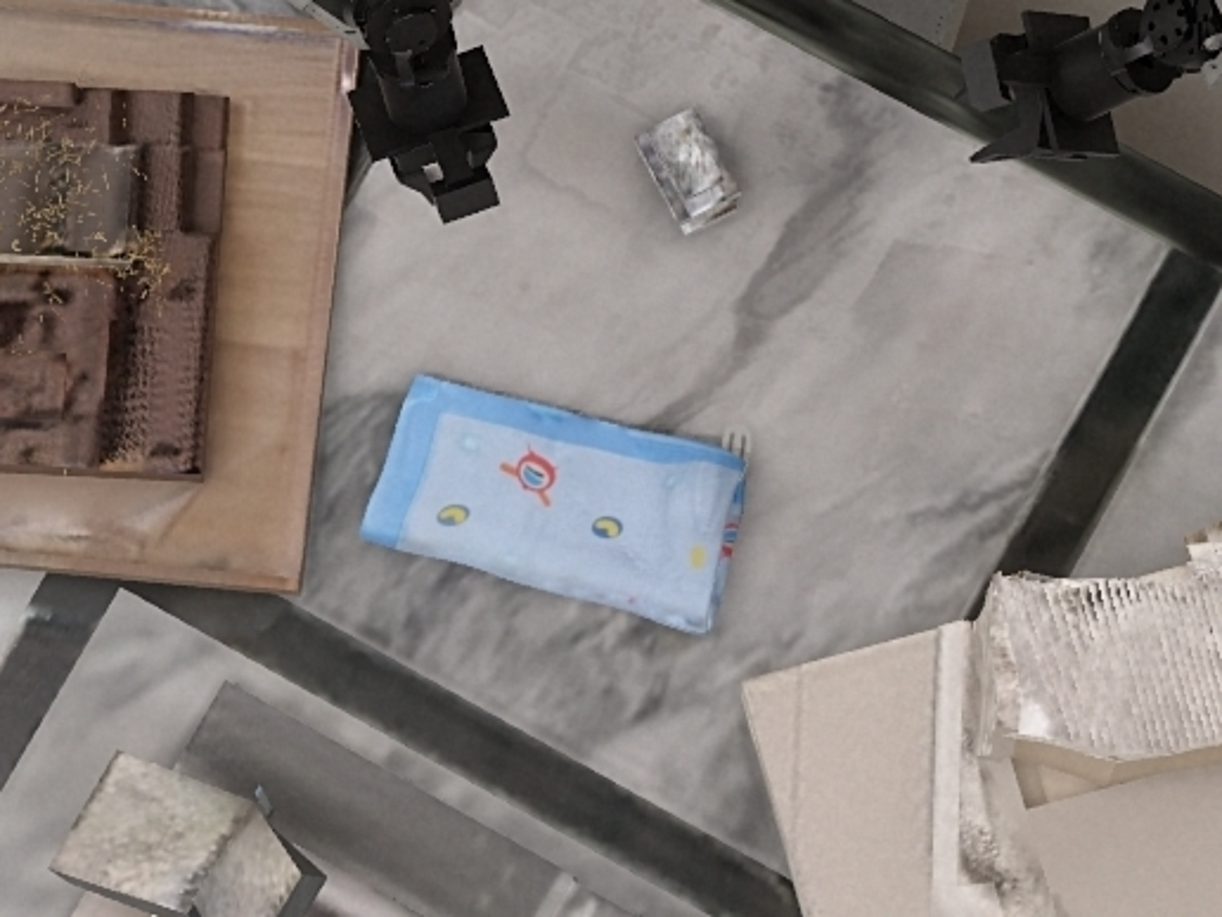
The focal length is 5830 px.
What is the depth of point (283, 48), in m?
4.323
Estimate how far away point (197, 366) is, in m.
4.242
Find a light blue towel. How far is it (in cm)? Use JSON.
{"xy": [517, 505], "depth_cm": 422.3}
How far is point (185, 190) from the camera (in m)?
4.276
